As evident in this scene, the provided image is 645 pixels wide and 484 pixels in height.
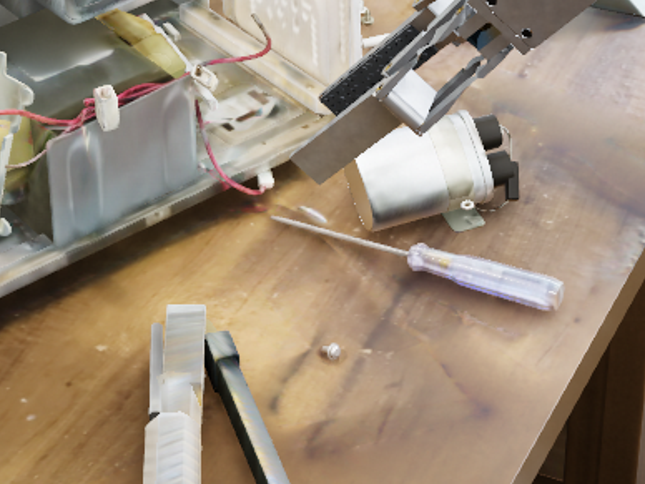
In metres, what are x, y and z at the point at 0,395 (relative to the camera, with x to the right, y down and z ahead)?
(-0.168, 0.080, 1.260)

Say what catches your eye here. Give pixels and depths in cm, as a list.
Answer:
- silver capacitor (406, 172): 135.4 cm
- clear handled screwdriver (532, 293): 130.1 cm

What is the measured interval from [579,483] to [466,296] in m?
0.649

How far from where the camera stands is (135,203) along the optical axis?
1335 mm

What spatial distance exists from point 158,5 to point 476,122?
25.4 centimetres

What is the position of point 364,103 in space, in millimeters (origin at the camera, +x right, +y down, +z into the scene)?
(21, -68, 1188)

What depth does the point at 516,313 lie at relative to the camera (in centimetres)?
130.9

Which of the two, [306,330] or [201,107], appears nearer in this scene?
[306,330]

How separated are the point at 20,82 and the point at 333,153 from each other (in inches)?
7.03

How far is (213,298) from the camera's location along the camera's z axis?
1321 millimetres

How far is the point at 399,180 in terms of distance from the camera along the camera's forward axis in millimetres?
1352

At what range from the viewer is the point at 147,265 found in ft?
4.411

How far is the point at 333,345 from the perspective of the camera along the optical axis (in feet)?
4.192

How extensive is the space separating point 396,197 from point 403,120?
7.56 inches

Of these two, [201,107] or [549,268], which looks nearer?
[549,268]

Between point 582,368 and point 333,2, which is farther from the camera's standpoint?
point 333,2

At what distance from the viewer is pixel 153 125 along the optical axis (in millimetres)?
1314

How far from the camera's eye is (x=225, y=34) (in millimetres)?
1470
